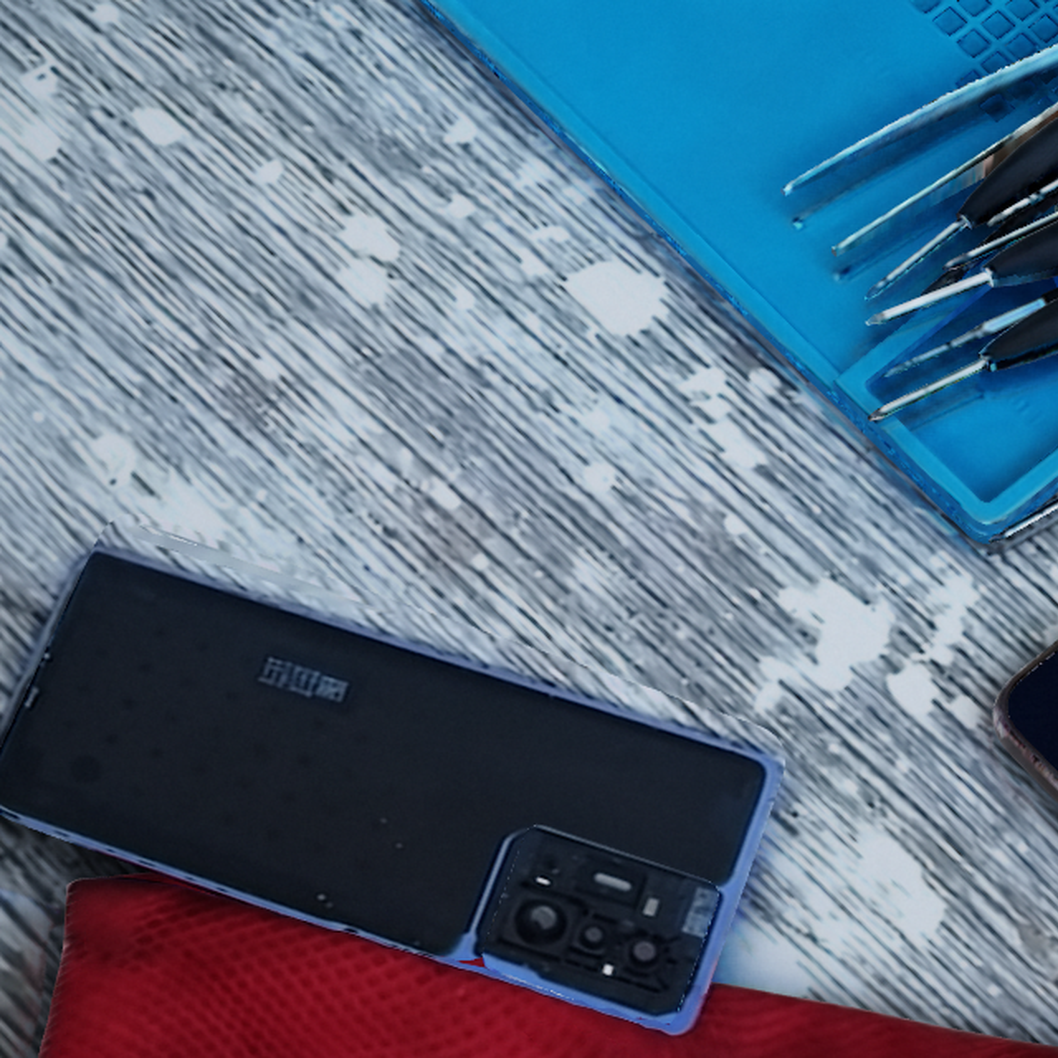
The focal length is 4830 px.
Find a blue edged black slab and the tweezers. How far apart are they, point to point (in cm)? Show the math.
Blue edged black slab: at (197, 746), depth ~ 104.5 cm
Tweezers: at (949, 108), depth ~ 113.2 cm
Offset across the image ~ 22.0 cm
Depth offset = 113.2 - 104.5 = 8.7 cm
Straight-line distance = sqrt(offset across the image**2 + depth offset**2) = sqrt(22.0**2 + 8.7**2) = 23.7 cm
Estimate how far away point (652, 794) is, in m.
1.05
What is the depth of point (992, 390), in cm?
110.4
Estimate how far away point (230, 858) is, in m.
1.03
